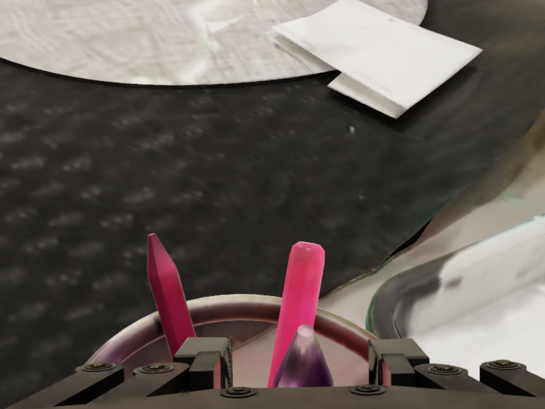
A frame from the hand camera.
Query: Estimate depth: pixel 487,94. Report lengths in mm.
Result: about 446 millimetres
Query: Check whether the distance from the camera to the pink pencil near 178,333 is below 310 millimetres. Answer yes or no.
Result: yes
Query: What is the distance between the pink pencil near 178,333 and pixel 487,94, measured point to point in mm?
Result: about 306 millimetres
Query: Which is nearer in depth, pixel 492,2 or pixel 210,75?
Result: pixel 210,75
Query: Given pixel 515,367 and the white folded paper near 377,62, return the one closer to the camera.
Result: pixel 515,367
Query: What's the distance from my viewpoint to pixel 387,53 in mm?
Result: about 463 millimetres
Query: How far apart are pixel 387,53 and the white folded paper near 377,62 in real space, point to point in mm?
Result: about 13 millimetres
